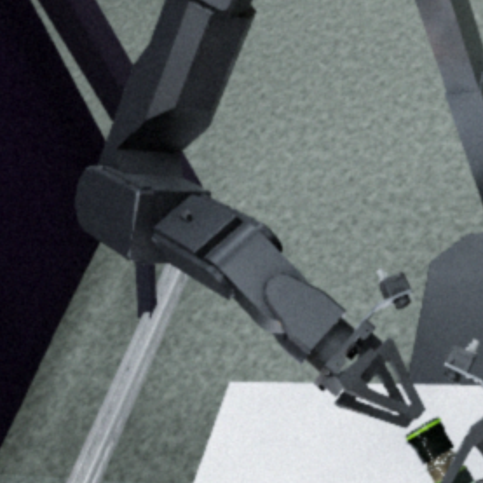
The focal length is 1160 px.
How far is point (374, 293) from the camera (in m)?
2.423
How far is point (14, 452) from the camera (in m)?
2.462
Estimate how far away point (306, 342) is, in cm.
113.6
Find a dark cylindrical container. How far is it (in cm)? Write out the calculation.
Location: (428, 435)
Edge pixels: (419, 425), (447, 470)
Size in the image = √((447 − 419)² + (470 − 425)²) = 53 px
Actual size ≈ 5.0 cm
Distance from the camera = focal length × actual size ÷ size in the image = 1160 × 5.0 ÷ 53 = 109.4 cm
